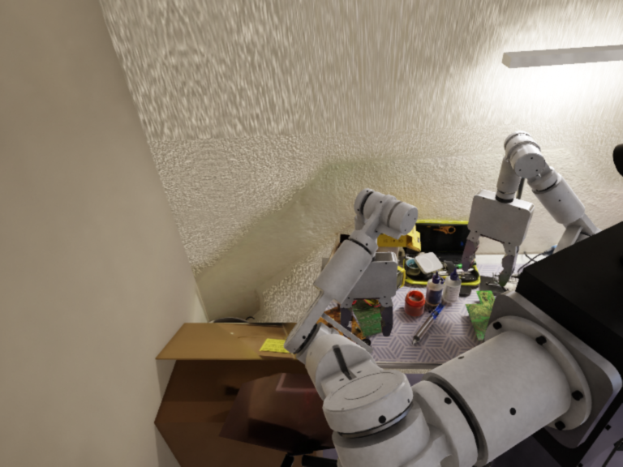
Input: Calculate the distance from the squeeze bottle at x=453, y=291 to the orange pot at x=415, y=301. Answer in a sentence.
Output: I get 0.13 metres.
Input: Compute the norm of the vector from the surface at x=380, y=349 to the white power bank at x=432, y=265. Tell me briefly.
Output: Somewhere around 0.40 metres.
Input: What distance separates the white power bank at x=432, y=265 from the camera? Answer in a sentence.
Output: It's 1.44 metres away.
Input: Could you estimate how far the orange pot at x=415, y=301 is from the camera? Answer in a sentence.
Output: It's 1.30 metres away.
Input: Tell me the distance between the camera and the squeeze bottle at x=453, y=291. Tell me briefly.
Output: Estimated at 1.31 metres.
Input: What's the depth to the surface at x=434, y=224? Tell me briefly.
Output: About 1.45 metres.
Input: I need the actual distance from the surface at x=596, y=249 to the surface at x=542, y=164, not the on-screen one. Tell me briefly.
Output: About 0.41 metres.
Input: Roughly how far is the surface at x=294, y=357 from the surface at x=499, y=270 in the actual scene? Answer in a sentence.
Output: I'd say 0.80 metres.
